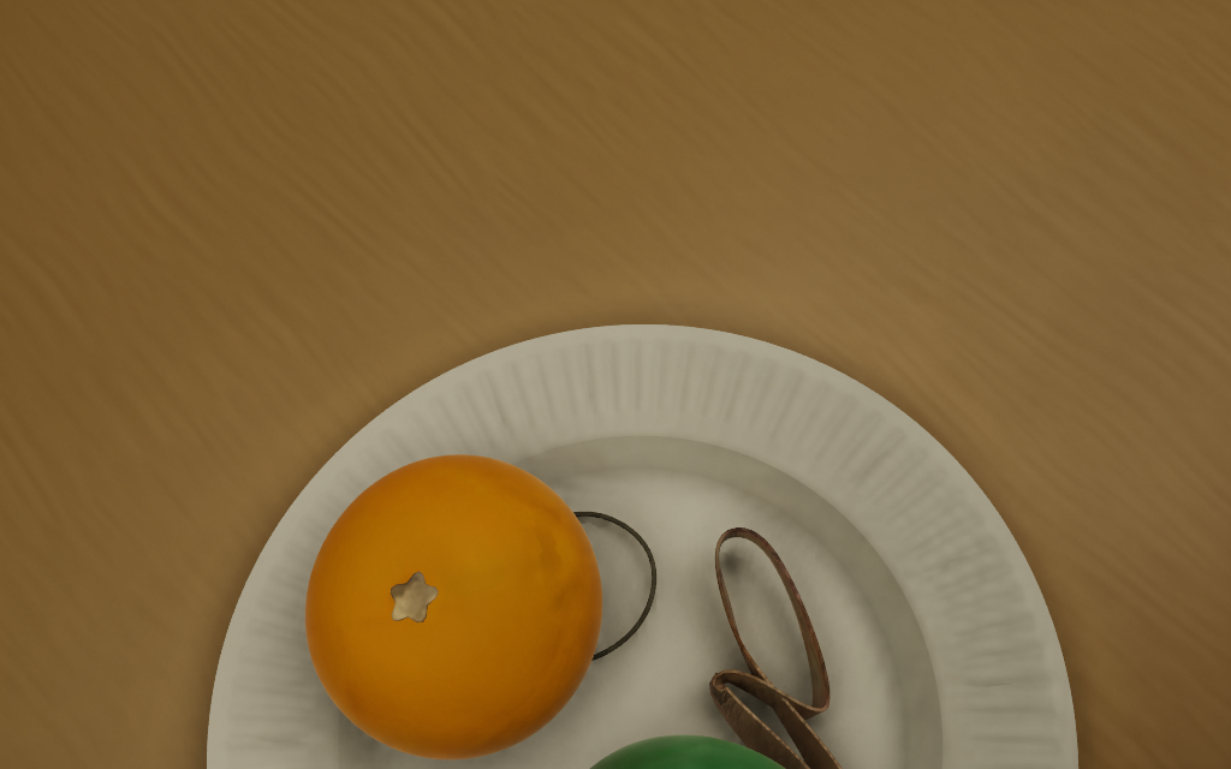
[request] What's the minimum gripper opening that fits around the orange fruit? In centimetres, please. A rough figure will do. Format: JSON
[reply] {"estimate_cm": 7}
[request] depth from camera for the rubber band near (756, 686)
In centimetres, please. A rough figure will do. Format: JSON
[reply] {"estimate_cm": 30}
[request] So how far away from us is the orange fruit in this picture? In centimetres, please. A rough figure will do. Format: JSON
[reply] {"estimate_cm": 25}
